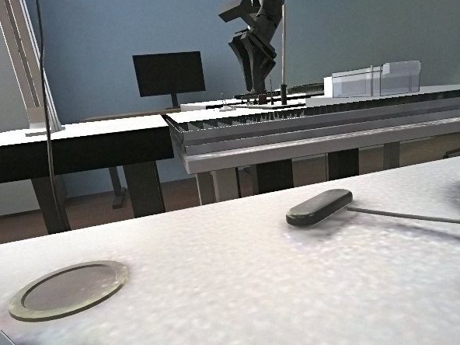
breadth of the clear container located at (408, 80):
2.4 inches
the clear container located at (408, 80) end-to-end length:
8.2 inches
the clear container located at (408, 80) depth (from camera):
28.7 inches
